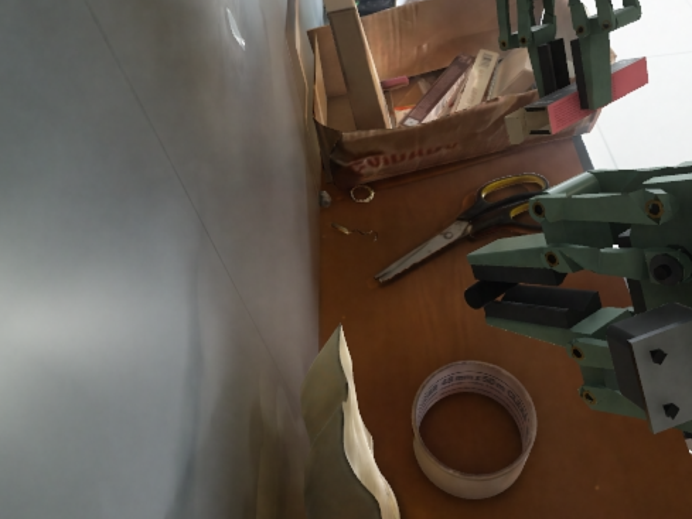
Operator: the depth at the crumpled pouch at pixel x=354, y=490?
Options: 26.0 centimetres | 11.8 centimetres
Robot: 26.0 centimetres
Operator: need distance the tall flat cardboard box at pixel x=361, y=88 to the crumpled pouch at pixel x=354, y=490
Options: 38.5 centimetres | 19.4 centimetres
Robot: 38.5 centimetres
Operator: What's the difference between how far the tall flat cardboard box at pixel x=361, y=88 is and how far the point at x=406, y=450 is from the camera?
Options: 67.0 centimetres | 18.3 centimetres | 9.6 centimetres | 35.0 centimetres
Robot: 9.6 centimetres
